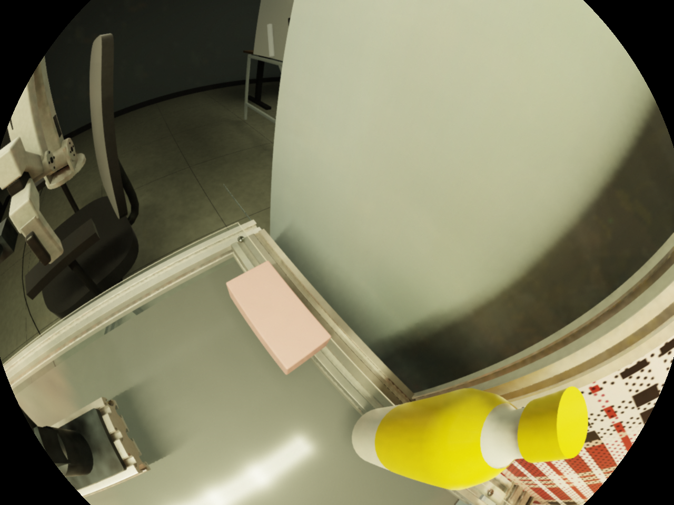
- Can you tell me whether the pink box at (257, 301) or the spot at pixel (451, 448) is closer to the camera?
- The spot at pixel (451, 448).
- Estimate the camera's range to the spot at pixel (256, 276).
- About 0.270 metres.
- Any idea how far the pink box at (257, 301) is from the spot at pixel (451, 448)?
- About 0.225 metres.
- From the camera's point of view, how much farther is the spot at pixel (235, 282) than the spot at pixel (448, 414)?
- About 0.160 metres.
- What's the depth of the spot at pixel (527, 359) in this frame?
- About 0.121 metres.
